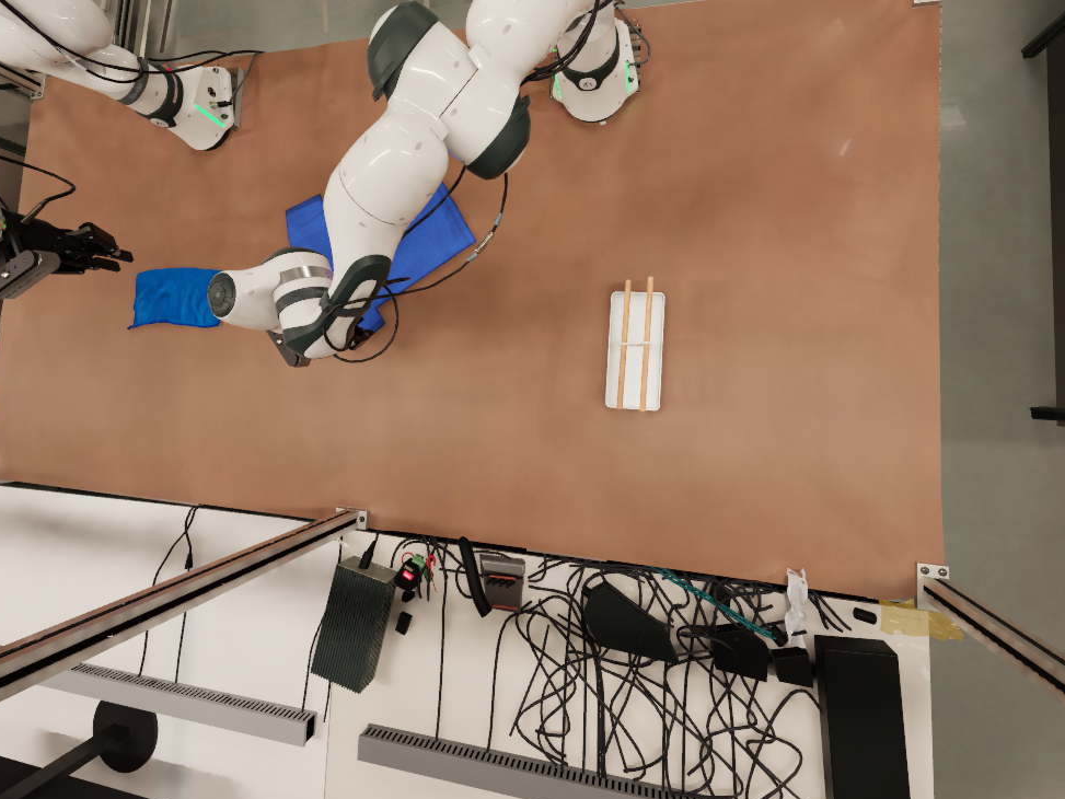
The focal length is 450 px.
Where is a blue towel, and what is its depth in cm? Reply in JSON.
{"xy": [166, 296], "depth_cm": 121.3}
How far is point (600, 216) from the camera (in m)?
0.99
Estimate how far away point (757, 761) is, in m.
0.84
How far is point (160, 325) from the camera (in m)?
1.22
